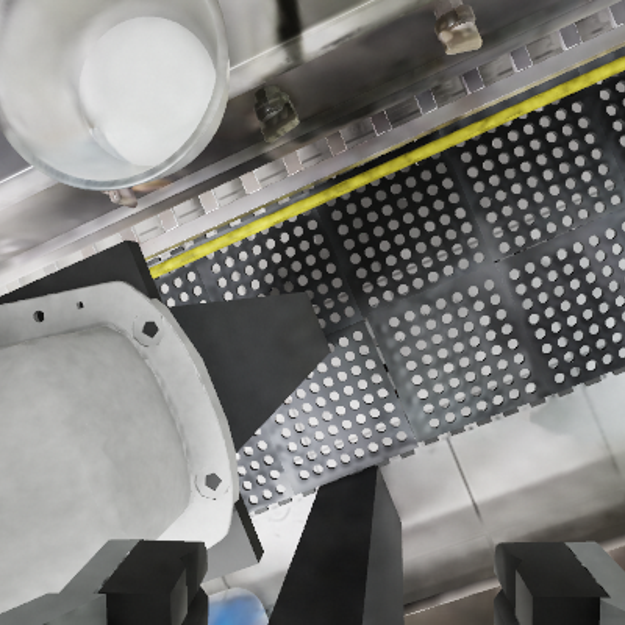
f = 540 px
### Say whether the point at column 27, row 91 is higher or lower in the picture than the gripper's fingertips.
The point at column 27, row 91 is higher in the picture.

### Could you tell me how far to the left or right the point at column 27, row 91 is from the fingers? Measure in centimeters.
21.5 cm left, roughly.

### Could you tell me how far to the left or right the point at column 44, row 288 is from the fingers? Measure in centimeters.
15.2 cm left, roughly.

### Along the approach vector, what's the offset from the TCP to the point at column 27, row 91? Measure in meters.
Around 0.276 m forward.

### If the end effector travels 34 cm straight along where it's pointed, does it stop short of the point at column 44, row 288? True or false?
False

